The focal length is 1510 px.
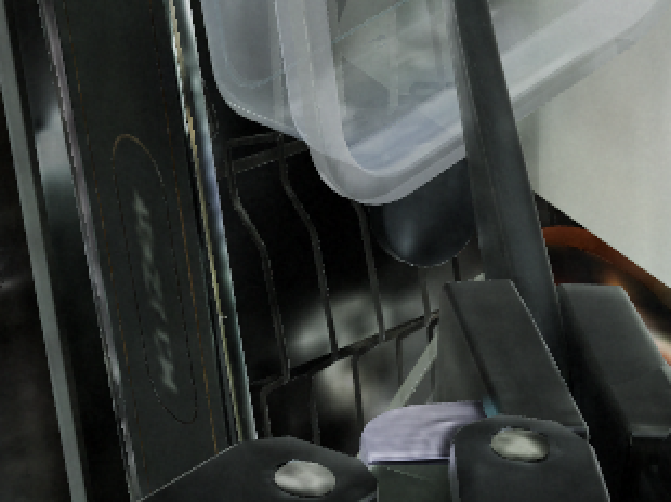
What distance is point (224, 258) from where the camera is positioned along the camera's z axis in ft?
1.493

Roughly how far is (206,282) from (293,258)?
0.187 metres

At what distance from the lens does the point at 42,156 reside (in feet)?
1.896

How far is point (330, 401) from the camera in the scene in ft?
2.269

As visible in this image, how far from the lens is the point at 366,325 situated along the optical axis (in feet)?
2.268

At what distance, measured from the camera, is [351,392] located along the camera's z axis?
697 millimetres

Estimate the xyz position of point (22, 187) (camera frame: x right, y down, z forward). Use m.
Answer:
(-0.119, -0.025, 0.569)

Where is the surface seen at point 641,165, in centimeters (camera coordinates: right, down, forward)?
(11.0, -3.0, 56.2)

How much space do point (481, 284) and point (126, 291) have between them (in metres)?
0.375

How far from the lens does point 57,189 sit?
585 millimetres

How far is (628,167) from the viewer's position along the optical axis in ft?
1.856

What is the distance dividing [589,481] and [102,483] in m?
0.535

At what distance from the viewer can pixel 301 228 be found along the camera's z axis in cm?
65.6

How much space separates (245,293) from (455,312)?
495 mm

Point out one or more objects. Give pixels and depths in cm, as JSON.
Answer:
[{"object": "table knife", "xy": [518, 249], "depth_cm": 16.8}]
